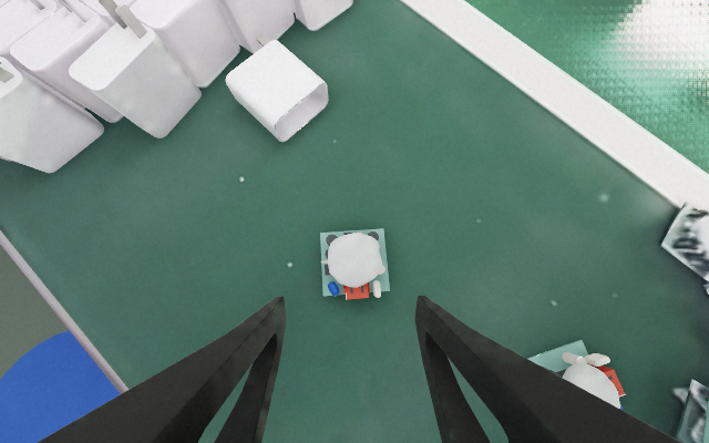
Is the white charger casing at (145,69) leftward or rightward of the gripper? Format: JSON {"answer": "left"}
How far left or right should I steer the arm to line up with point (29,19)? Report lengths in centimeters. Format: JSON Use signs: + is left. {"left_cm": 19.2}
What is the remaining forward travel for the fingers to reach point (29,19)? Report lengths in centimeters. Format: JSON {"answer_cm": 10.8}
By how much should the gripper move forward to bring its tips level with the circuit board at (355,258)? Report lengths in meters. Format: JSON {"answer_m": 0.048}
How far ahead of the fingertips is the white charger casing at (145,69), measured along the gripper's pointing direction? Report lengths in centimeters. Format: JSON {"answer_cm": 9.9}
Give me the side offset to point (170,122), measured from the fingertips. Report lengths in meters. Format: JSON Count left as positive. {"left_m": 0.133}
